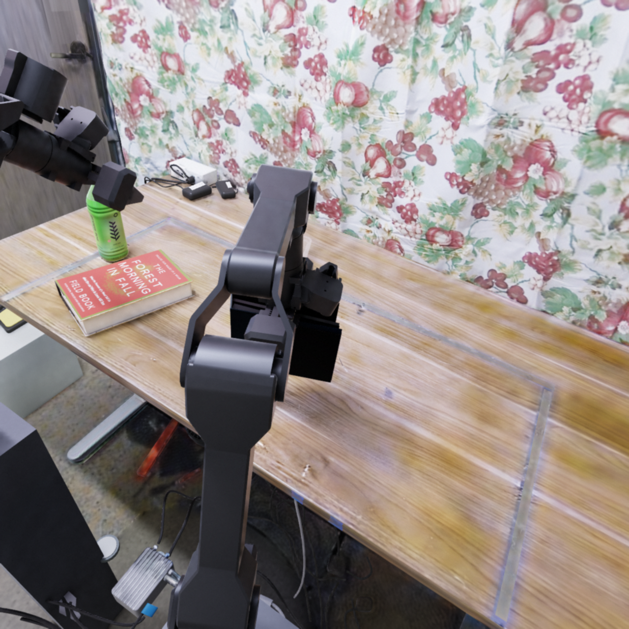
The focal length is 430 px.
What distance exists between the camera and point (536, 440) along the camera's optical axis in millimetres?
781

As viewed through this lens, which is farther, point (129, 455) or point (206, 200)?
point (129, 455)

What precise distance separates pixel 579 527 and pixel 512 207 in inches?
26.65

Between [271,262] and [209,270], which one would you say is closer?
[271,262]

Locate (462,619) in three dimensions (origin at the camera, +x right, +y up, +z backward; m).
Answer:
(0.452, -0.929, -1.318)

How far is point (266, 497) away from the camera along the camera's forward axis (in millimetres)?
1538

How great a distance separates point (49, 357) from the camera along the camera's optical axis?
65.10 inches

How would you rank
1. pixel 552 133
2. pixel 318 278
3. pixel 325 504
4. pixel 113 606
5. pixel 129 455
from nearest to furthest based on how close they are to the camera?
pixel 318 278 < pixel 325 504 < pixel 552 133 < pixel 113 606 < pixel 129 455

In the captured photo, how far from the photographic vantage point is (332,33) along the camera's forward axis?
3.236 ft

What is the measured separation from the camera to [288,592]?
132.1cm

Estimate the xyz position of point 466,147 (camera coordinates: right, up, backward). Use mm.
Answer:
(337, 371, -962)

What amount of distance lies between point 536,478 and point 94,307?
0.864 metres

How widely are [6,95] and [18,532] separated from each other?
69.9 cm

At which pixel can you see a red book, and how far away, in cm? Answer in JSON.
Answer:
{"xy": [128, 300], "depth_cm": 87.8}

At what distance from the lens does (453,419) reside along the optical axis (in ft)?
2.609

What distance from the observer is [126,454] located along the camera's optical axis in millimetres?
1600

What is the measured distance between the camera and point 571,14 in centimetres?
77.5

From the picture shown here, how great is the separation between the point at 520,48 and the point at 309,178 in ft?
2.084
